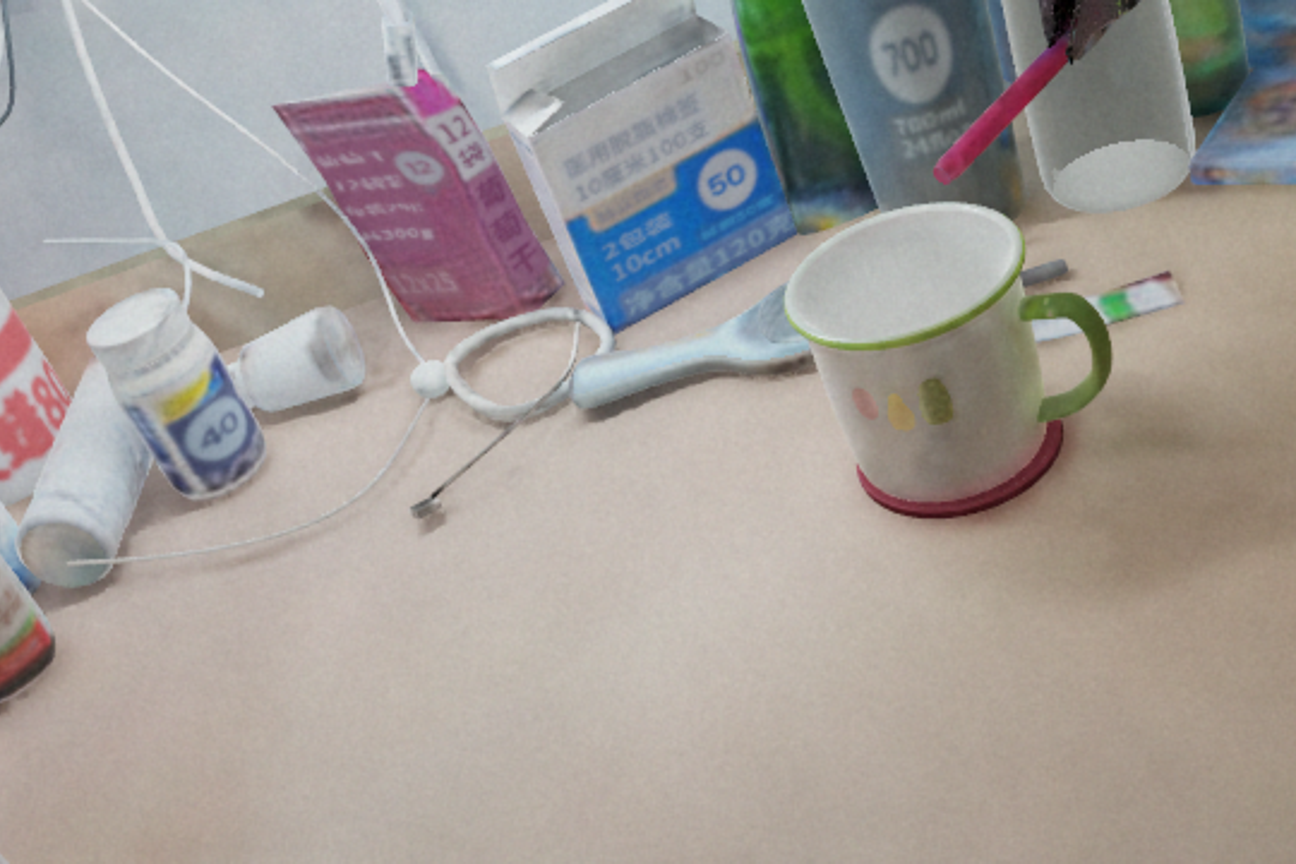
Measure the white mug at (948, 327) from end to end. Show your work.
True size ≈ 12.2 cm
Edges: (890, 211), (1019, 470)
Size in the image = √((1019 - 890)² + (470 - 211)²) = 289 px
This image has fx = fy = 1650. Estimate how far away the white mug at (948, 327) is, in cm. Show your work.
Distance from the camera = focal length · true size / size in the image = 1650 · 12.2 / 289 = 69.7 cm
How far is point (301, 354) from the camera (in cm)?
92.2
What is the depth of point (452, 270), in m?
0.937
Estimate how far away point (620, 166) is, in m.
0.853
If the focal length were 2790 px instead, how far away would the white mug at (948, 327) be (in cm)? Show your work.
Distance from the camera = focal length · true size / size in the image = 2790 · 12.2 / 289 = 117.8 cm
